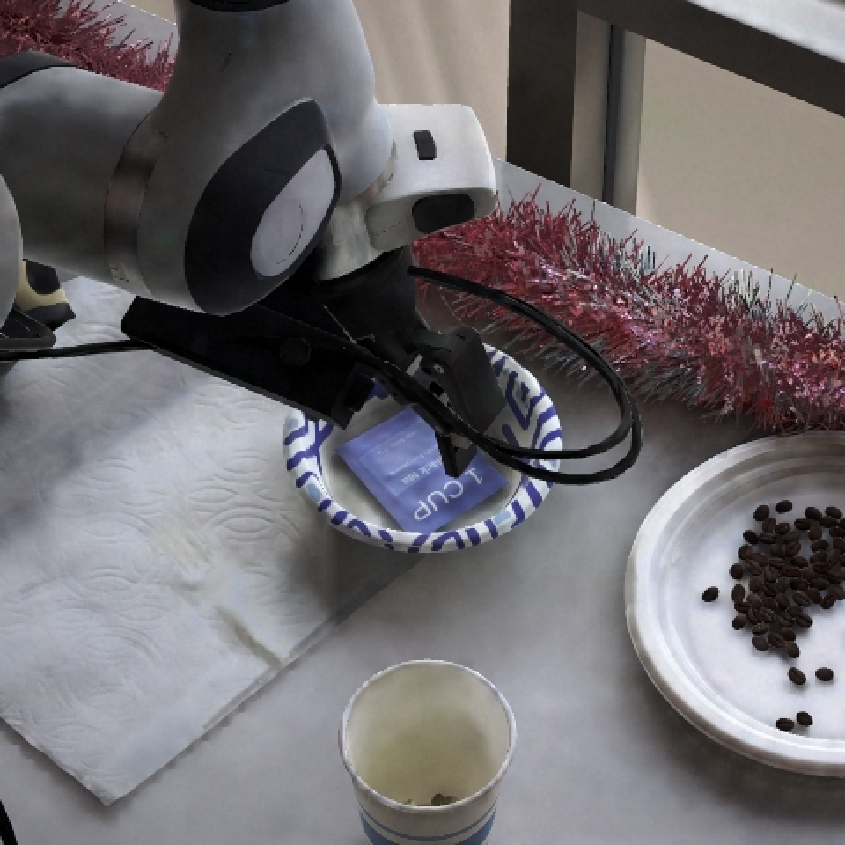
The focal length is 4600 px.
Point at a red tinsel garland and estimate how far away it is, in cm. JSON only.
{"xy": [680, 319], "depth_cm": 251.9}
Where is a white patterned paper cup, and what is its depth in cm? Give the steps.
Pixel: (462, 740)
Endpoints: (339, 752), (514, 752)
Size in pixels = 514 − 339 = 175 px
Actual size ≈ 8.6 cm
Distance from the camera = focal length × actual size ÷ size in pixels = 4600 × 8.6 ÷ 175 = 226.1 cm
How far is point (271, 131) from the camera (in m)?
2.14
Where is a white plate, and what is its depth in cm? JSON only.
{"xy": [837, 742], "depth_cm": 238.8}
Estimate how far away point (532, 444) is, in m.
2.49
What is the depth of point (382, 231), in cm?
225.1
